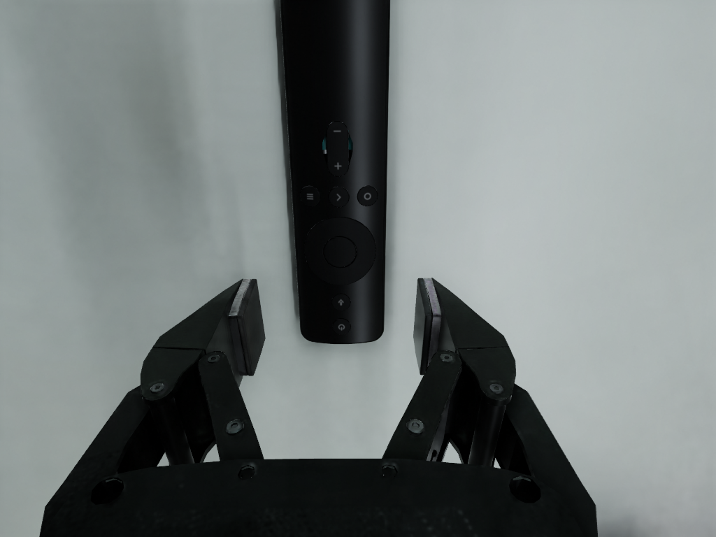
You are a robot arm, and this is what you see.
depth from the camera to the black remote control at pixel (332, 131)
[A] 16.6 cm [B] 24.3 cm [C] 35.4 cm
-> [A] 16.6 cm
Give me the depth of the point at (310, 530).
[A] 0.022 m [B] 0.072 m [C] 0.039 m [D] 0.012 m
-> [B] 0.072 m
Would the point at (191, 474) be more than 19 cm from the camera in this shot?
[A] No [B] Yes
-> [A] No
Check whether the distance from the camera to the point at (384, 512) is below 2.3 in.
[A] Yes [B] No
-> [B] No
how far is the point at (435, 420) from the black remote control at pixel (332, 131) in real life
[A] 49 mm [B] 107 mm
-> [B] 107 mm
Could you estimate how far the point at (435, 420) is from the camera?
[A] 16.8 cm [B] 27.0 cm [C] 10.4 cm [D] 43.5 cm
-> [C] 10.4 cm
